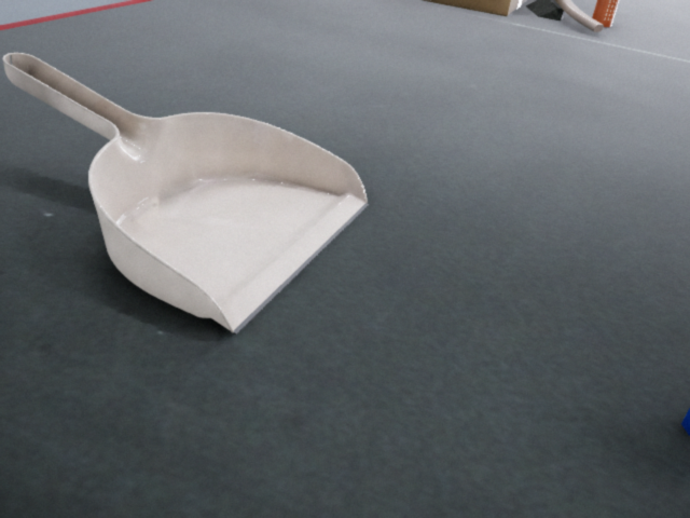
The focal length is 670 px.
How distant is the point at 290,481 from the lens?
333mm

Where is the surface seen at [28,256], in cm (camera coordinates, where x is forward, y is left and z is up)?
(46.9, 22.3, 0.2)

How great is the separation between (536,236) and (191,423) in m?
0.351

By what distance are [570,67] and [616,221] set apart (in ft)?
1.942

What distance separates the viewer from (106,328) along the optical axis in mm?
413

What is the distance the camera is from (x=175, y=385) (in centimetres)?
37.9

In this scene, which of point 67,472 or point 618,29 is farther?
point 618,29

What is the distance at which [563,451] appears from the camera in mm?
366

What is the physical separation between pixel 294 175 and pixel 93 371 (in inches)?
11.20

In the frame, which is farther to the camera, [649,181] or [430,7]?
[430,7]

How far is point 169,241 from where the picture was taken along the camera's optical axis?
19.85 inches

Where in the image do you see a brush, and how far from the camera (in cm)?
(539, 5), 155.3 cm

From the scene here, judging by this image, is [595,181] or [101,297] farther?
[595,181]

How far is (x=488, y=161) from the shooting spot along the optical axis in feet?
2.361

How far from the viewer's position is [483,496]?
1.097 feet

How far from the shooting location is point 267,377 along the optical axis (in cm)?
39.1

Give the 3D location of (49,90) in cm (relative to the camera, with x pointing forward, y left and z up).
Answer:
(52.5, 23.4, 13.3)

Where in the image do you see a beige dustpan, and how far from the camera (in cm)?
(258, 212), 55.9 cm

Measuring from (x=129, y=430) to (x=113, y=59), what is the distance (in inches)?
26.09
